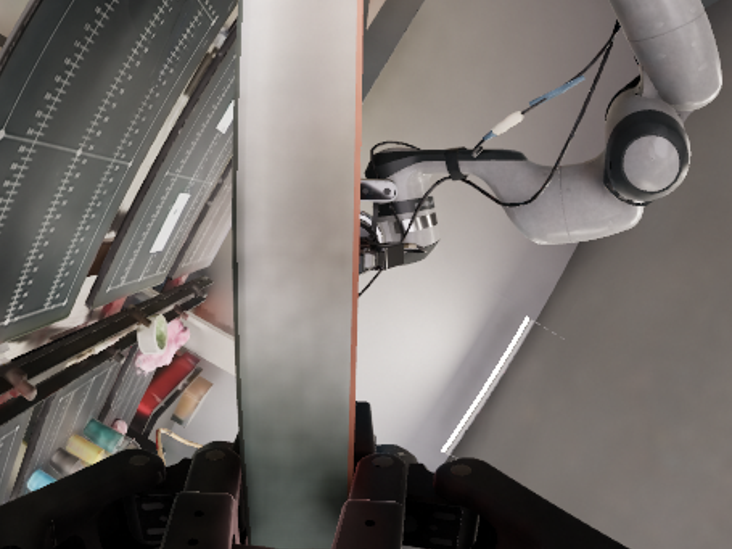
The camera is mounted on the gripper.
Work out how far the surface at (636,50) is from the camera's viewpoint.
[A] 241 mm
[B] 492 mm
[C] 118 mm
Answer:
B
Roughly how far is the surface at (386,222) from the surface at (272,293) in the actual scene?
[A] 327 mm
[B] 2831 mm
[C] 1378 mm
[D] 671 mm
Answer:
D
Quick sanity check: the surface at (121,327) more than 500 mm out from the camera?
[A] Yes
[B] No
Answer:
A
